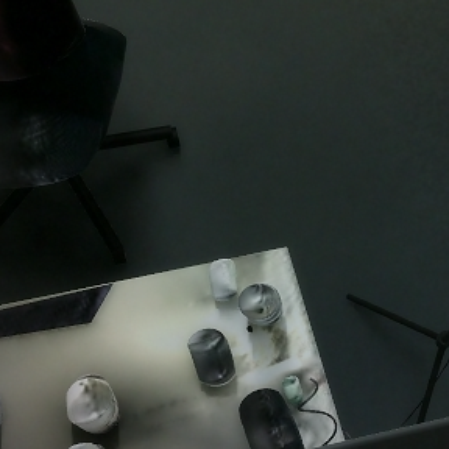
<question>Okay, and how long is the dark grey container at [217, 359] (cm)? Roughly is fine. Answer in JSON.</question>
<answer>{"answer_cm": 11}</answer>
<question>How far should the jaws open to grab the dark grey container at [217, 359] (cm)? Roughly is fine. Answer in JSON.</question>
<answer>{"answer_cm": 7}</answer>
<question>Now determine: the black chair or the dark grey container at [217, 359], which is farther from the camera? Answer in JSON.</question>
<answer>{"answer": "black chair"}</answer>
